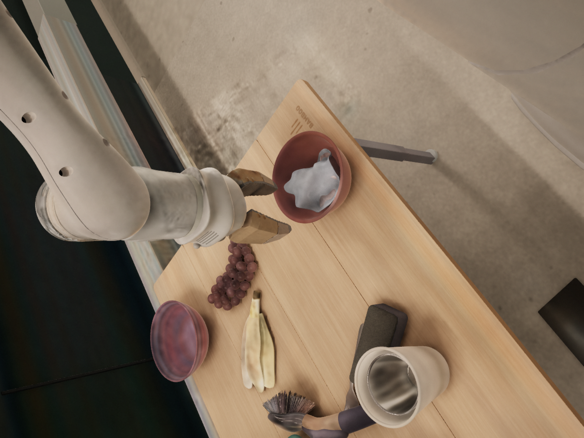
Prompt: Camera-to-point <287, 400> range? Answer in a sentence.
Response: In this image, the depth of point <287, 400> is roughly 0.809m.

Prompt: Camera-to-crumpled grey cloth at <315, 193> range? Answer in a sentence.
Response: In this image, the depth of the crumpled grey cloth at <315, 193> is roughly 0.772m.

Prompt: Camera-to-purple bowl at <183, 357> range? Answer in a sentence.
Response: In this image, the depth of the purple bowl at <183, 357> is roughly 1.039m.

Prompt: Camera-to-point <363, 265> range? Answer in a sentence.
Response: In this image, the depth of point <363, 265> is roughly 0.776m.

Prompt: Camera-to-point <406, 333> range? Answer in a sentence.
Response: In this image, the depth of point <406, 333> is roughly 0.722m.

